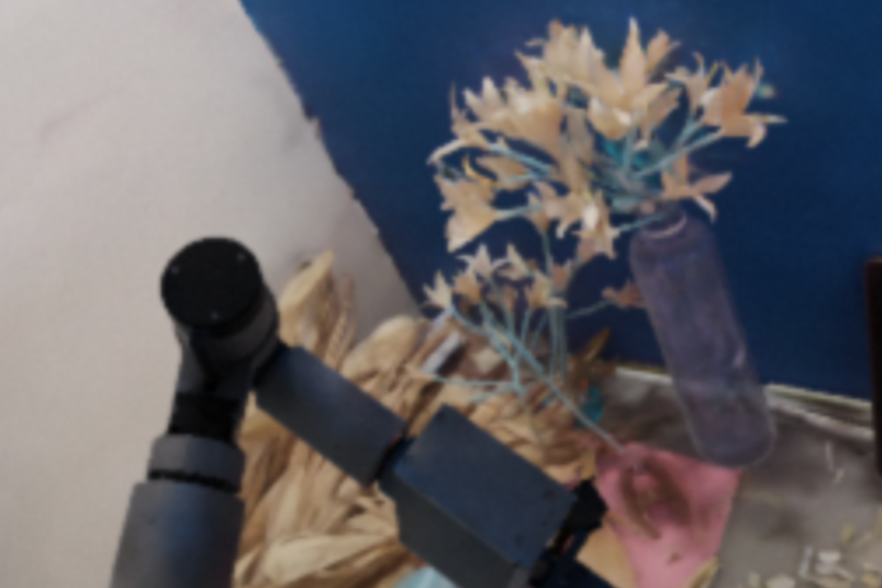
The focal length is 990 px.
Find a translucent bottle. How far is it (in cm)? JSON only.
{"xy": [701, 379], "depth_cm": 73.3}
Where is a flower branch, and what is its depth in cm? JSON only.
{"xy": [624, 295], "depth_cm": 75.9}
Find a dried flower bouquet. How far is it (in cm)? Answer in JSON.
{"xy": [502, 110], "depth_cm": 64.4}
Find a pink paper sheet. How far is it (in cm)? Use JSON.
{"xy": [712, 512], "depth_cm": 74.6}
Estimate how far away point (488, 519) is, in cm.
45.9
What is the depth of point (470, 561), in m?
0.512
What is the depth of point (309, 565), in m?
0.757
